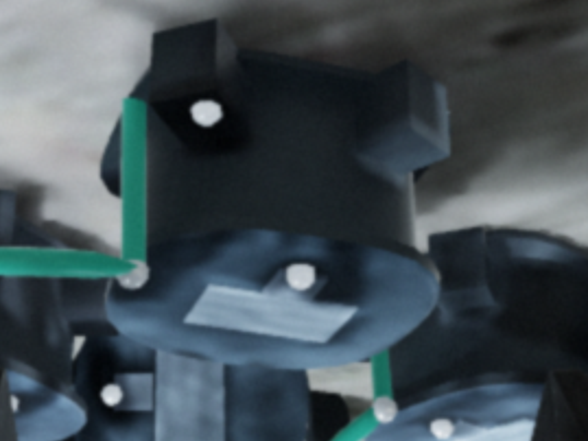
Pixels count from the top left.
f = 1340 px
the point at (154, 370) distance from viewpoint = 7 inches
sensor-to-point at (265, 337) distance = 6 inches
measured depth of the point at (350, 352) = 6 inches
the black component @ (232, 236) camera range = 5 inches
